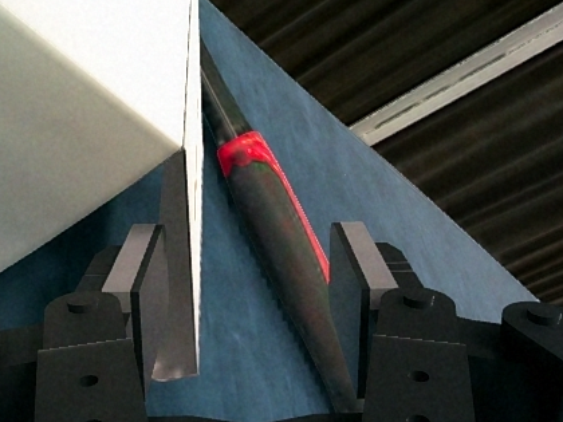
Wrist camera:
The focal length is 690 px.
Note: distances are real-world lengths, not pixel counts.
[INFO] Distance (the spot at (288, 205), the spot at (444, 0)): 46.0 centimetres.
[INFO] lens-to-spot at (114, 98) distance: 12.2 centimetres.
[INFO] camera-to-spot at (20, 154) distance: 12.8 centimetres.
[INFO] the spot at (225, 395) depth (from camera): 25.2 centimetres.
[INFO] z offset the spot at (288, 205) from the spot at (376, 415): 23.2 centimetres.
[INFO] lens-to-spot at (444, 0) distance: 68.7 centimetres.
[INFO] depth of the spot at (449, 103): 84.9 centimetres.
